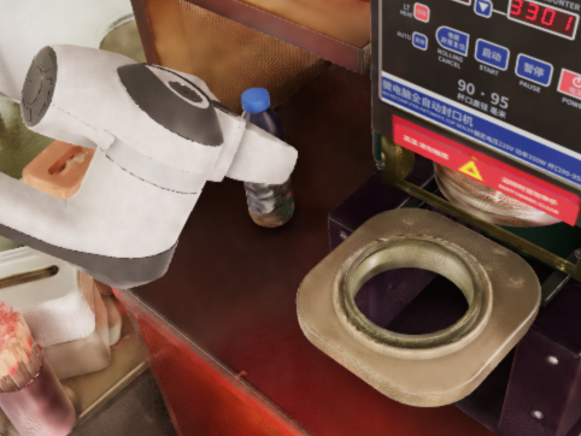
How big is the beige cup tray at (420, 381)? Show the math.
Real size ≈ 15.7 cm
Edges: (350, 235), (502, 358)
Apparent size = sqrt((502 - 350)^2 + (358 - 235)^2) = 196 px
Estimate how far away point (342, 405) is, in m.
0.744
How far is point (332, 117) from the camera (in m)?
1.032
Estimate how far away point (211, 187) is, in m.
0.982
